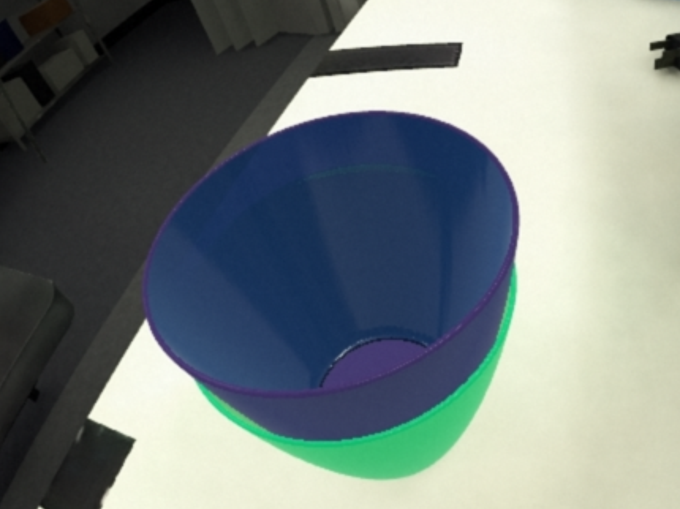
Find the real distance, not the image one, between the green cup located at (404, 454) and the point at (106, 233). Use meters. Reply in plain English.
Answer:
The straight-line distance between the green cup located at (404, 454) and the point at (106, 233) is 1.809 m.
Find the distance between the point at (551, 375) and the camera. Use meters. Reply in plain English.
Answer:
Along the camera's viewing axis, the point at (551, 375) is 0.157 m out.
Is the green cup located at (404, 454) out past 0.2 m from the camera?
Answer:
no
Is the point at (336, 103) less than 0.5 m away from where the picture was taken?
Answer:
yes
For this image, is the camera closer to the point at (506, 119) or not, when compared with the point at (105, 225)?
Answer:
yes
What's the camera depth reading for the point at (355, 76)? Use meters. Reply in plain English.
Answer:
The image puts the point at (355, 76) at a depth of 0.328 m.
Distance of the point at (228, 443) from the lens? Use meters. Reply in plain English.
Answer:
The point at (228, 443) has a depth from the camera of 0.170 m.
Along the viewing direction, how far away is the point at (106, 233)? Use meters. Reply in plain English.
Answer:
The depth of the point at (106, 233) is 1.662 m.
